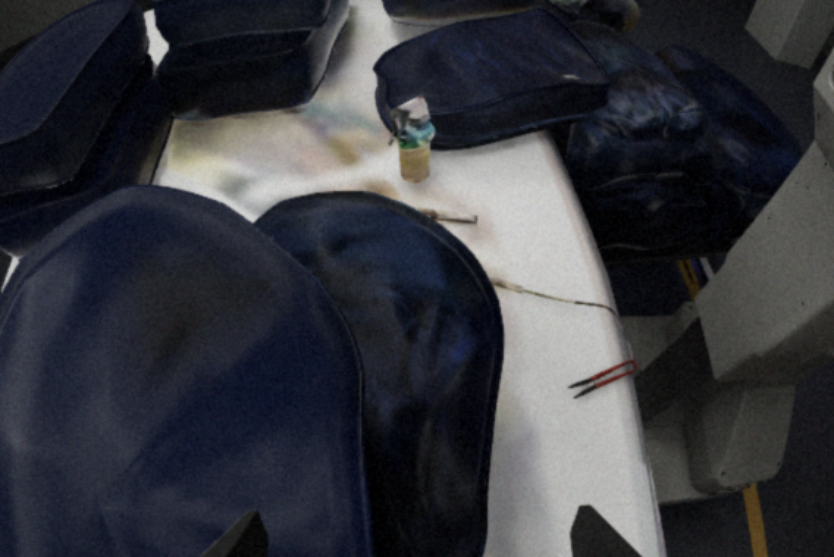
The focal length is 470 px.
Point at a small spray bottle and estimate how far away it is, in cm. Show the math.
Position in the image: (416, 165)
Opposite edges: (390, 136), (431, 140)
Size in pixels = √((431 − 390)² + (140 − 136)²) = 41 px
True size ≈ 6.0 cm
Depth = focal length × true size ÷ size in pixels = 470 × 6.0 ÷ 41 = 68.8 cm
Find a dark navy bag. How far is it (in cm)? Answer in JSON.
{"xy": [649, 197], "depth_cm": 74.7}
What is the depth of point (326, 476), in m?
0.218
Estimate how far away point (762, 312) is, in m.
0.554
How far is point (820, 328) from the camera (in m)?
0.475
